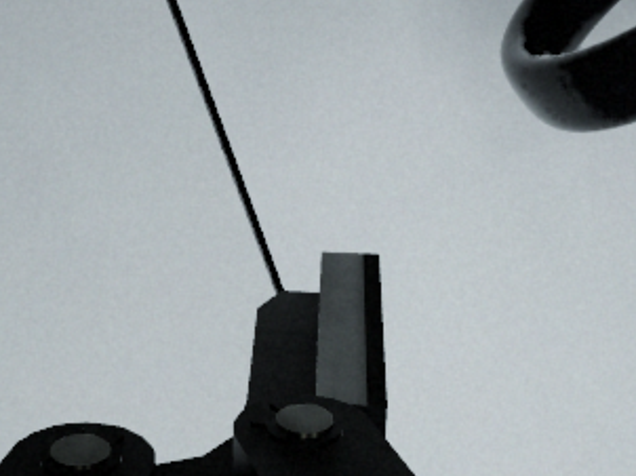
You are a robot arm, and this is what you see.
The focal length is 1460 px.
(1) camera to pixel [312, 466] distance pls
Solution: Approx. 11.6 centimetres.
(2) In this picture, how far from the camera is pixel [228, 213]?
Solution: Approx. 30.1 centimetres.
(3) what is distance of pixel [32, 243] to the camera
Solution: Approx. 29.8 centimetres.
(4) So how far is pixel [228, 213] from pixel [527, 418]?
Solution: Approx. 8.3 centimetres.
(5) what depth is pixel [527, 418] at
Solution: Approx. 32.4 centimetres.
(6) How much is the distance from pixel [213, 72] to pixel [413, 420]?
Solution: Approx. 9.0 centimetres.
